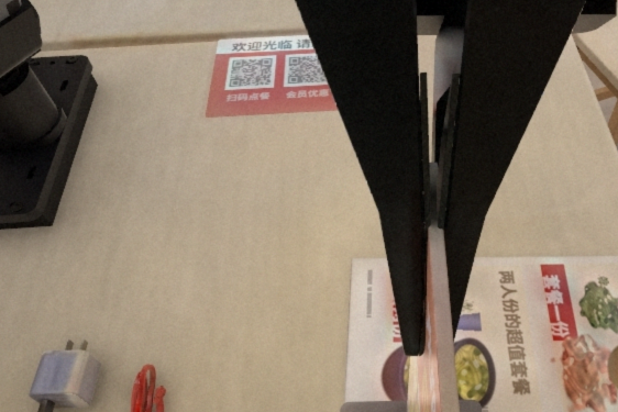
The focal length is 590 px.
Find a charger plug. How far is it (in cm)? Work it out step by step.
Pixel: (66, 371)
Edges: (56, 407), (76, 349)
Apparent size = sqrt((76 - 56)^2 + (407 - 349)^2) = 61 px
Real size: about 4.3 cm
Depth = focal length * real size / apparent size = 590 * 4.3 / 61 = 41.6 cm
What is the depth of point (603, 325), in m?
0.443
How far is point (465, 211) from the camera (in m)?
0.111
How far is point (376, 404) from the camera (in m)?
0.243
